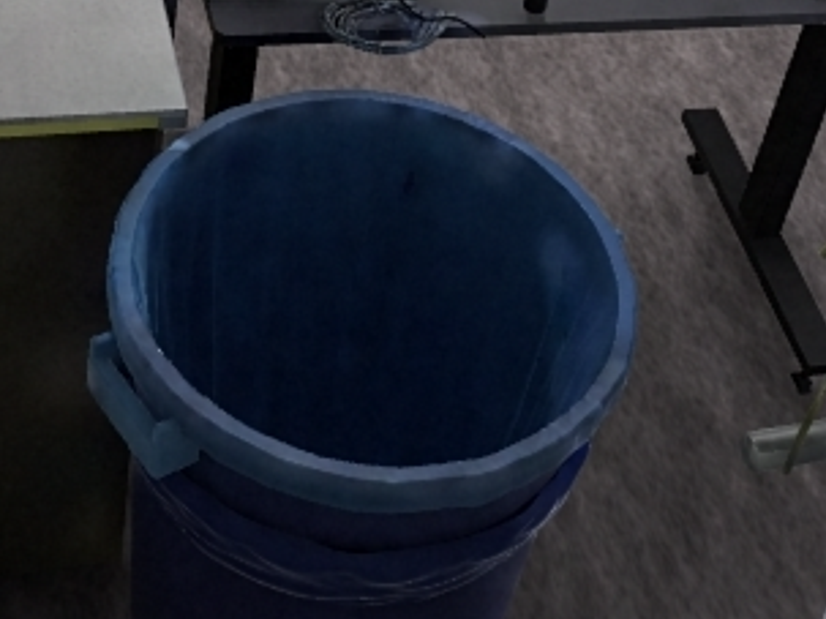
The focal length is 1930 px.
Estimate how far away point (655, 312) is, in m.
3.270
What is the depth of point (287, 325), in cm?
240.2
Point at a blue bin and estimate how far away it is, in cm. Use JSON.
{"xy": [391, 448], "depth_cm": 252.3}
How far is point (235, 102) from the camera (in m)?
2.714
